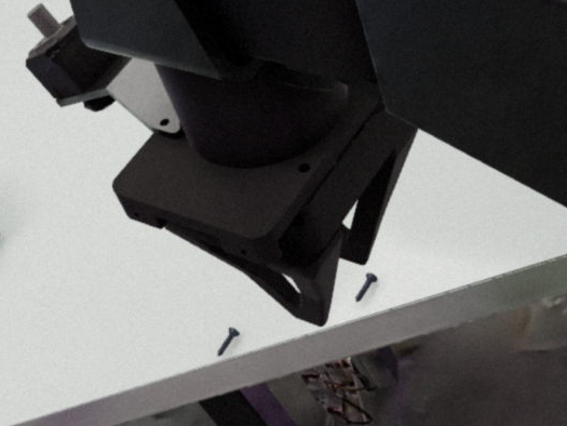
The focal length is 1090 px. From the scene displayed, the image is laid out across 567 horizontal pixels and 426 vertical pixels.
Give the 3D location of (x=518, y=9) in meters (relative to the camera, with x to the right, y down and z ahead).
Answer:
(0.044, -0.038, 0.204)

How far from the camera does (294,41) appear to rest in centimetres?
28.5

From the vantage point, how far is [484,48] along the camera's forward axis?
22.1cm

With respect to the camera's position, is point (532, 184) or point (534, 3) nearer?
point (534, 3)

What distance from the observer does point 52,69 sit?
0.406 meters

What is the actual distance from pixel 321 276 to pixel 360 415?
902 mm

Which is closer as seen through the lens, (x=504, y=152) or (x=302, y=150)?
(x=504, y=152)

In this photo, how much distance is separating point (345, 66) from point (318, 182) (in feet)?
0.231

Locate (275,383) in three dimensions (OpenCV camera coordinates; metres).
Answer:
(-0.012, 0.264, 1.694)

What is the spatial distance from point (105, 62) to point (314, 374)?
2.753ft

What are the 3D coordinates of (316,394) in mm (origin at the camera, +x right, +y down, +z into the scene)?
(38, 203, 1228)

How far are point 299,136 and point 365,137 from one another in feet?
0.110

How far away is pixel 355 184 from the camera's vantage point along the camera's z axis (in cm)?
36.7

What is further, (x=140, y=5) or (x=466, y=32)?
(x=140, y=5)

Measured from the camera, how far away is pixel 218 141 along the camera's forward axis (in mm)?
345

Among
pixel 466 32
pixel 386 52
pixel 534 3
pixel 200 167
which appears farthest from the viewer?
pixel 200 167

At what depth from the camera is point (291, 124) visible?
13.42 inches

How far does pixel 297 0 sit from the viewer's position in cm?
27.2

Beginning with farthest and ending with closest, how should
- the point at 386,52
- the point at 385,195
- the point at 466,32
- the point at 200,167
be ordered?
the point at 385,195, the point at 200,167, the point at 386,52, the point at 466,32

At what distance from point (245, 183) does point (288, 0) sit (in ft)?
0.285

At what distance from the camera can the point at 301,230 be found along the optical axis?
34.9 centimetres

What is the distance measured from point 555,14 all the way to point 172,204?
0.178 m

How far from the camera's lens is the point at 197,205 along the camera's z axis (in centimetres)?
34.6
